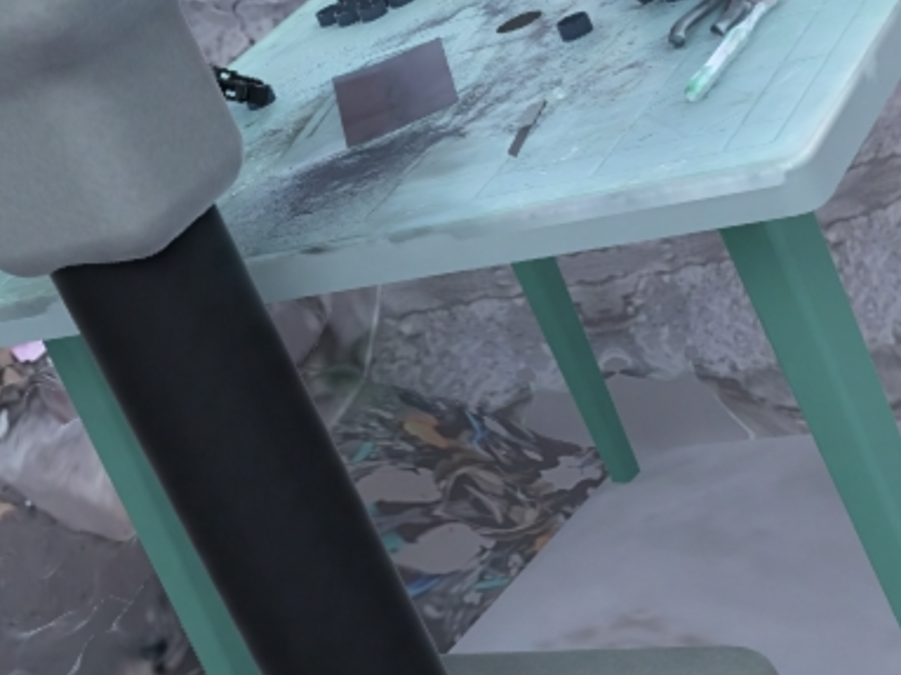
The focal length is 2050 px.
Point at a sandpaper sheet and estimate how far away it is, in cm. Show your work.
Location: (424, 92)
Opposite edges: (338, 113), (451, 71)
Apparent span = √((451 − 338)² + (113 − 71)²) = 121 px
True span ≈ 10.8 cm
Distance from the camera = focal length × true span / apparent span = 2050 × 10.8 / 121 = 183.0 cm
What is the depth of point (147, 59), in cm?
140.8
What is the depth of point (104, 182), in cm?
138.1
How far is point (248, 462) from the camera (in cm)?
148.5
